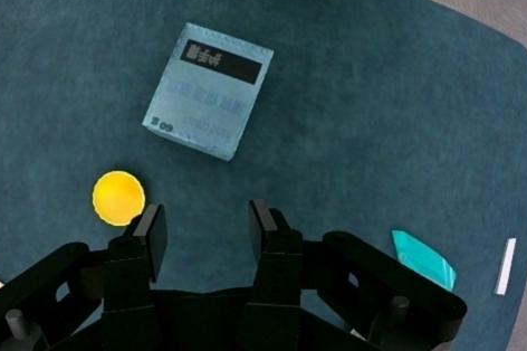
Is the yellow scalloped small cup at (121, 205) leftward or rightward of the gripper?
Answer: left
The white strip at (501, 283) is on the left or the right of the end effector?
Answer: right
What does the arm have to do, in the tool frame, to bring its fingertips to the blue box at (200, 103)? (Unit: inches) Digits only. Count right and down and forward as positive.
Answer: (-0.2, -2.1, 3.4)
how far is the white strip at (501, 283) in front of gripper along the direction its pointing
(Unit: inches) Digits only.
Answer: 3.5
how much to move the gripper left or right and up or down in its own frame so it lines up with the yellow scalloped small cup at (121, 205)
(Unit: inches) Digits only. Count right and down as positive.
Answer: (-3.2, 1.7)
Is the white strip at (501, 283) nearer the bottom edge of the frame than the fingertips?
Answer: yes
